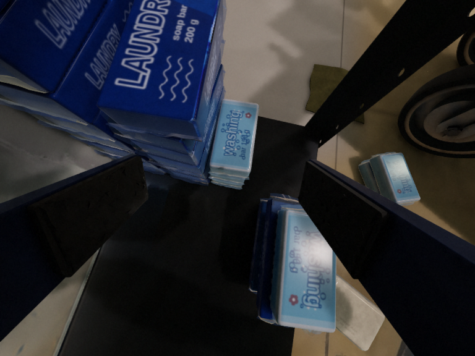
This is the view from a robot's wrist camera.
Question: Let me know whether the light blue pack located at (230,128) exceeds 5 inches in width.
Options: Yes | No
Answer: No

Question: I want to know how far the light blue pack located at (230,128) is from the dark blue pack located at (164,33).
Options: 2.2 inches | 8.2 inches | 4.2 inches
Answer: 4.2 inches

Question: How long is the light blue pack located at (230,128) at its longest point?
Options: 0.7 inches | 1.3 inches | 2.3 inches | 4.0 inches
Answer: 4.0 inches

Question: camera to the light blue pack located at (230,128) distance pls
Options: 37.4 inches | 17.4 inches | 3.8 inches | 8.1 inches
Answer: 8.1 inches

